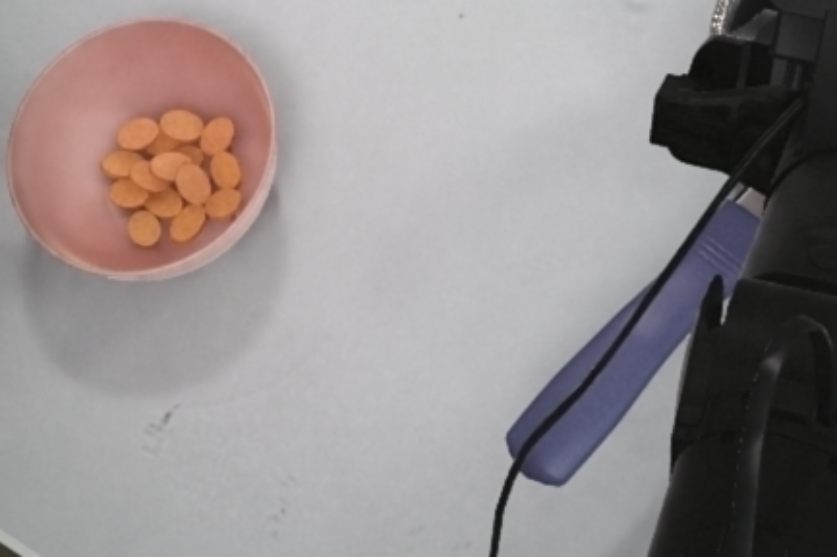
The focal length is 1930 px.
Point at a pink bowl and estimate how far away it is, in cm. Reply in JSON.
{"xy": [60, 186], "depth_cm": 94.6}
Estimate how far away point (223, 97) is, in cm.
95.8
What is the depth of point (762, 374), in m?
0.47
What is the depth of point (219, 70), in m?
0.95
